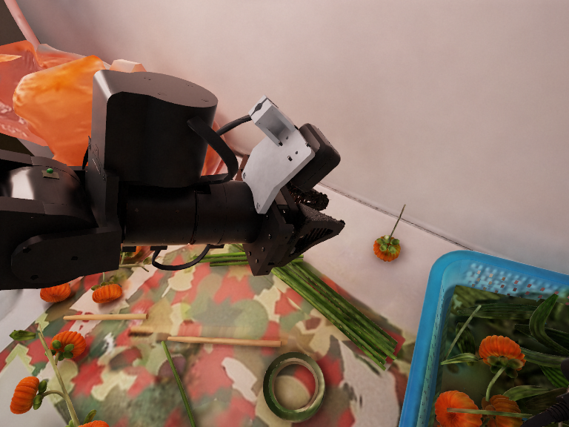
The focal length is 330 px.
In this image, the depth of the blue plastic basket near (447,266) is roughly 13 in.
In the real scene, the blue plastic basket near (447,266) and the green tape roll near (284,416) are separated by 9 in, point to point.
